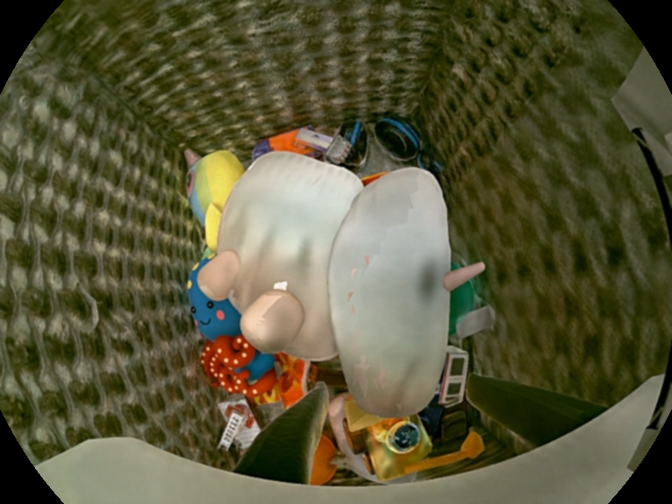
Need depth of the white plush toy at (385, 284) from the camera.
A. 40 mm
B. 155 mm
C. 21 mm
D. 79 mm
B.
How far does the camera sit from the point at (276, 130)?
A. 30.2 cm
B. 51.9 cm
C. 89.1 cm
A.
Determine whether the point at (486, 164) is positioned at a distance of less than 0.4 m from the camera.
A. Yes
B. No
A.
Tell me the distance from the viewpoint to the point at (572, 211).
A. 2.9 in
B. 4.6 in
B.
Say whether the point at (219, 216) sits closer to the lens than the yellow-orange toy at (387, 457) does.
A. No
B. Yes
A.
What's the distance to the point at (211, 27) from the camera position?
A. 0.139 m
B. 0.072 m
A.
